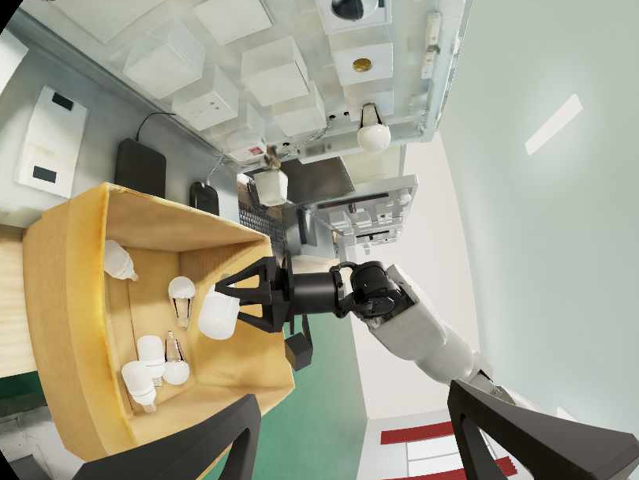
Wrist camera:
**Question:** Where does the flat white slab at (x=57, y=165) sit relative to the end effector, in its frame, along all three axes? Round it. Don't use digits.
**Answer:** Left: fifteen inches, up: five inches, forward: six inches

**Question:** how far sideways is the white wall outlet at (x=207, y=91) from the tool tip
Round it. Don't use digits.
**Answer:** Left: nine inches

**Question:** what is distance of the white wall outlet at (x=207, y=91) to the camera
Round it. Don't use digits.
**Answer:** Fourteen inches

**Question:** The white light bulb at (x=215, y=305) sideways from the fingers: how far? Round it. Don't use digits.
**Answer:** Left: six inches

